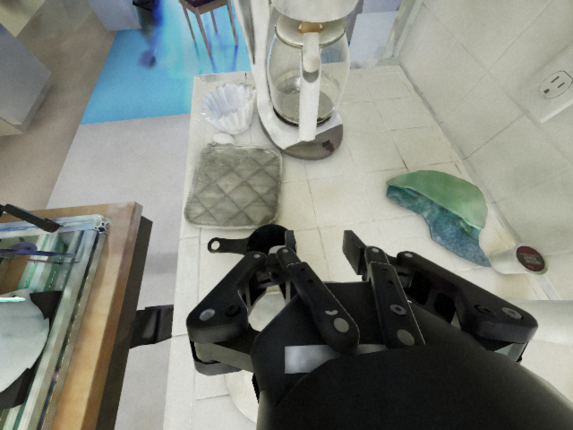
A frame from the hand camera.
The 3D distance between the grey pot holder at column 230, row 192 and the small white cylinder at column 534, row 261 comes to 51.8 cm.
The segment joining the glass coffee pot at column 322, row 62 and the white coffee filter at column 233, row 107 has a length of 28.2 cm.
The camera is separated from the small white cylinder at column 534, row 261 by 28.6 cm.
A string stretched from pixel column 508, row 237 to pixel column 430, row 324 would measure 45.5 cm.
